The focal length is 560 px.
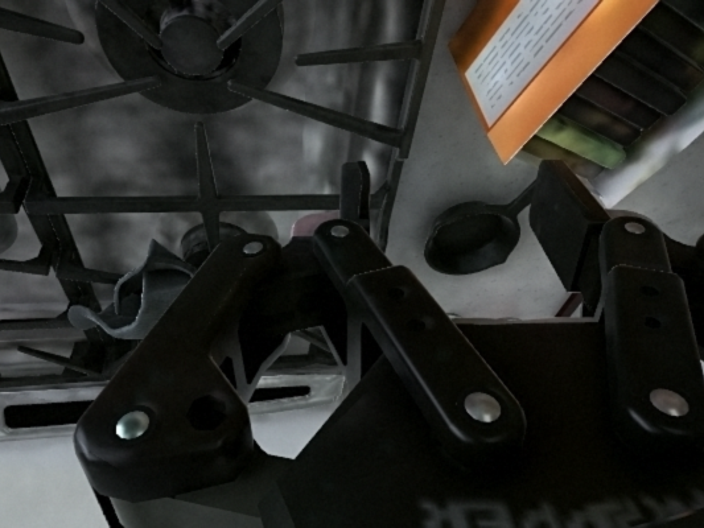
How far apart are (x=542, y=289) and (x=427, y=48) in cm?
39.1

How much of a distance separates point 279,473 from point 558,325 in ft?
0.182

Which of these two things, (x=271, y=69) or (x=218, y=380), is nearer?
(x=218, y=380)

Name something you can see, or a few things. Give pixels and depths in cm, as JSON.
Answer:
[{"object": "small black pan", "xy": [493, 235], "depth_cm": 56.0}, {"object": "green packet", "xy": [569, 133], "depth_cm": 32.0}]

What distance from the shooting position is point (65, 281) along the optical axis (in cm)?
50.9

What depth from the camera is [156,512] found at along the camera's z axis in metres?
0.081

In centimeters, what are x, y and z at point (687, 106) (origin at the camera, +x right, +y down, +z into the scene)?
(19.2, -9.1, 31.8)

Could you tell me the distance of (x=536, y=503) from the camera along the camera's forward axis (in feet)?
0.230

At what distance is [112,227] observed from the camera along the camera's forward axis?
0.527 meters

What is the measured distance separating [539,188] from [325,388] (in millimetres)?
516

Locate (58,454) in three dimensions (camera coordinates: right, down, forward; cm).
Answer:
(-33.1, 21.5, 62.7)

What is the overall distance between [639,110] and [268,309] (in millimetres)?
288

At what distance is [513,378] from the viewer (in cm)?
8.9

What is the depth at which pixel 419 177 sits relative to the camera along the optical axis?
1.604ft

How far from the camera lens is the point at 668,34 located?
0.931 feet

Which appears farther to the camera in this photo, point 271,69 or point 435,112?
point 435,112

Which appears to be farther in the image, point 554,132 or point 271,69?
point 271,69

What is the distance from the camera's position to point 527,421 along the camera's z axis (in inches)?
3.19
